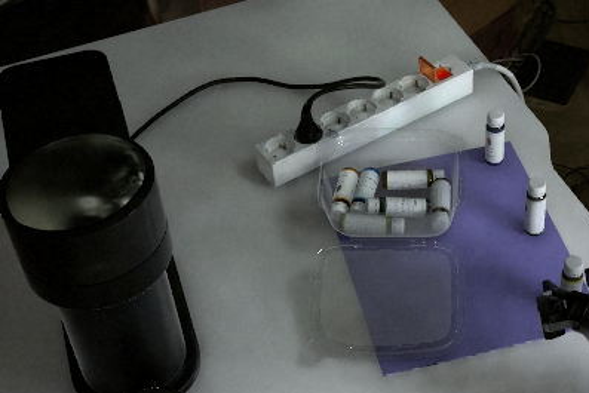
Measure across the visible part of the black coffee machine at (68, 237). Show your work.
Actual span ~ 13.9 cm
Opposite edges: (15, 251), (165, 214)
Apparent span = sqrt((165 - 15)**2 + (251 - 214)**2) = 154 px
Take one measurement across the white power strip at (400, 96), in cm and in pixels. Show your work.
Actual span ~ 6.0 cm
Opposite edges: (393, 81), (413, 121)
Apparent span = sqrt((413 - 393)**2 + (121 - 81)**2) = 45 px
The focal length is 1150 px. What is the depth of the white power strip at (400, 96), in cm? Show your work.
Distance = focal length * actual span / apparent span = 1150 * 6.0 / 45 = 153.3 cm
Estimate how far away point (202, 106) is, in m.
1.60
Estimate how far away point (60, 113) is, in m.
1.13
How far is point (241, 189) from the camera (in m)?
1.48
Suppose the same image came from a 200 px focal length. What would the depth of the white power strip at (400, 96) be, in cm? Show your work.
Distance = focal length * actual span / apparent span = 200 * 6.0 / 45 = 26.7 cm
